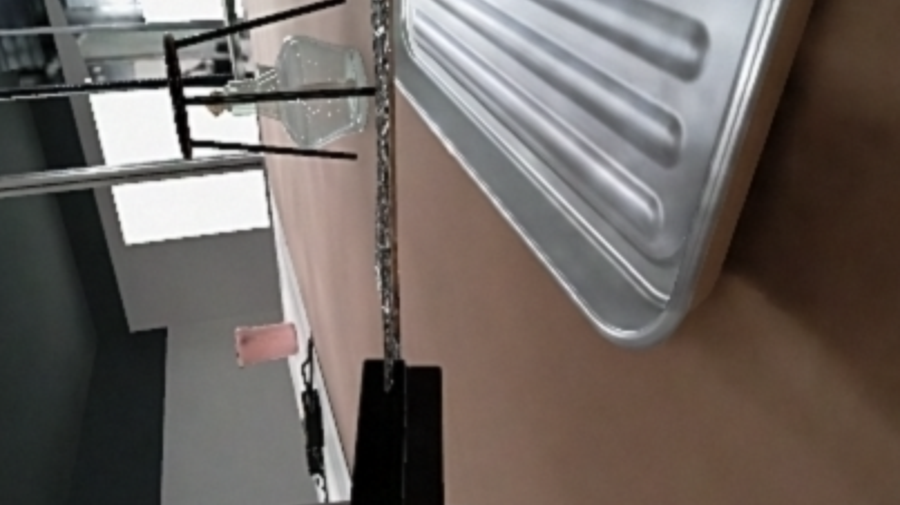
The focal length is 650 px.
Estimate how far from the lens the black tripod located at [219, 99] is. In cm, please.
39.6 centimeters

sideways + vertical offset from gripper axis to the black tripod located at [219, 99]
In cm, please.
11.6 centimeters left, then 4.0 centimeters down

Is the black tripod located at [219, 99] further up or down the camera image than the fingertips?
up

